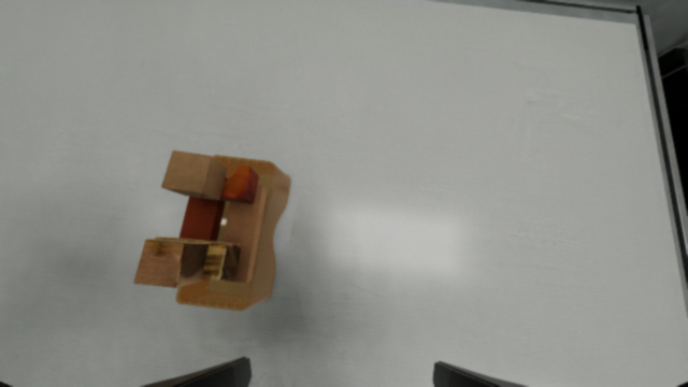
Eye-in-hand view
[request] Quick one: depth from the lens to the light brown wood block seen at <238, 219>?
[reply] About 22.3 cm.
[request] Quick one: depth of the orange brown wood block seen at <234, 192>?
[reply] About 19.9 cm.
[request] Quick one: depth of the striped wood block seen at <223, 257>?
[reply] About 18.7 cm.
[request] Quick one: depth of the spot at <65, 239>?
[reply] About 29.6 cm.
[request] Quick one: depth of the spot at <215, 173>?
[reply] About 18.4 cm.
